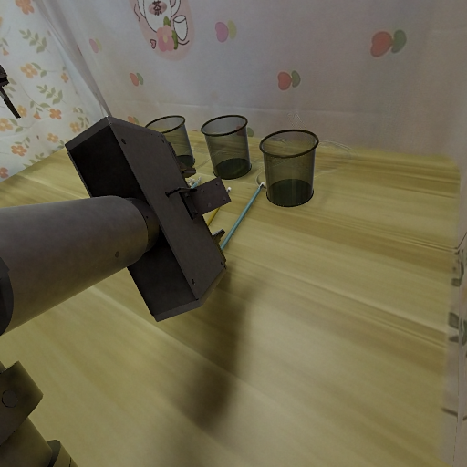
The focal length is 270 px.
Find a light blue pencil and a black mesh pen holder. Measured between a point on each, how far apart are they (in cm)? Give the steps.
Light blue pencil: pixel (246, 210), depth ≈ 46.1 cm
Black mesh pen holder: pixel (230, 142), depth ≈ 49.5 cm
Offset across the image ≈ 13.2 cm
Depth offset = 49.5 - 46.1 = 3.4 cm
Distance = √(offset across the image² + depth offset²) = √(13.2² + 3.4²) = 13.6 cm
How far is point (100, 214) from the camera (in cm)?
13.8
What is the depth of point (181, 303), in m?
0.201
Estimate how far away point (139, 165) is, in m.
0.194
